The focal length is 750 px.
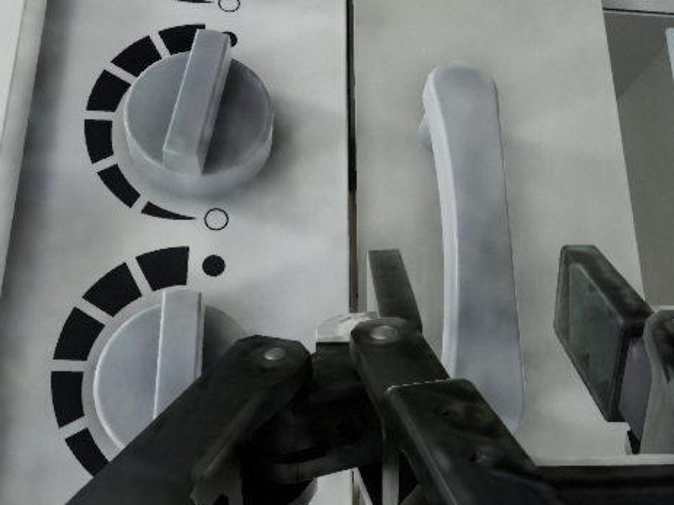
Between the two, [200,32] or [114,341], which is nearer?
[114,341]

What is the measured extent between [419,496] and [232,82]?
0.14 metres

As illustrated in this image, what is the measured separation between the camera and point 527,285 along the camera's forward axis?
0.686ft

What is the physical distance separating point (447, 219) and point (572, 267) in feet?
0.12

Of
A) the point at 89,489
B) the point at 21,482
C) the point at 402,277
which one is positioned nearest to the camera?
the point at 89,489

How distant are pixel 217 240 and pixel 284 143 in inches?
1.38

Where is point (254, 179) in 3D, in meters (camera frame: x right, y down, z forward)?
(-0.023, -0.020, 0.207)

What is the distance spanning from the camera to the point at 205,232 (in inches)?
7.87

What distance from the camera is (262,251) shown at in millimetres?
200

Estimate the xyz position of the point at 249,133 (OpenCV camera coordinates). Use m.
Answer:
(-0.023, -0.031, 0.197)

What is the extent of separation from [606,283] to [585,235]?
7.4 cm

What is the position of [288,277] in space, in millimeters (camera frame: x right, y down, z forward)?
(-13, 7, 198)

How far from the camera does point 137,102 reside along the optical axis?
19.6 cm

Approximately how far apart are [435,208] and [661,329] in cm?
9.7

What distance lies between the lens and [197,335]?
166 mm

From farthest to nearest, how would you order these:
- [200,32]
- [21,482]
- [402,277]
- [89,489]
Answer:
[200,32] → [21,482] → [402,277] → [89,489]

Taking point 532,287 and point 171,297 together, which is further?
point 532,287

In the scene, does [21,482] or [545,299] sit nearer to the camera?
[21,482]

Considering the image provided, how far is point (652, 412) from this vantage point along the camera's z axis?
4.61 inches

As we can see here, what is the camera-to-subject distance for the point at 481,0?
0.788 ft

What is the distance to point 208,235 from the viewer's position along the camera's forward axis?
0.20m

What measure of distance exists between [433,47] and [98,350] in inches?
5.23

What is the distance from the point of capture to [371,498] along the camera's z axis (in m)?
0.12
